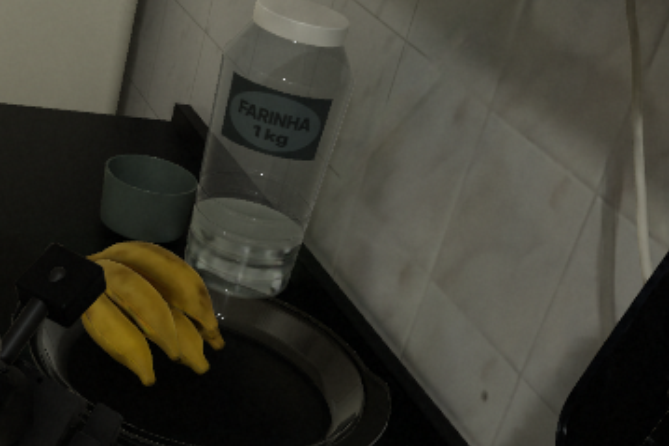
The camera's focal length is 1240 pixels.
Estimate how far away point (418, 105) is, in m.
1.130
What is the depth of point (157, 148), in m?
1.548
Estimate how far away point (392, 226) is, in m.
1.171
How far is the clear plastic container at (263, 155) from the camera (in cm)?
120.0
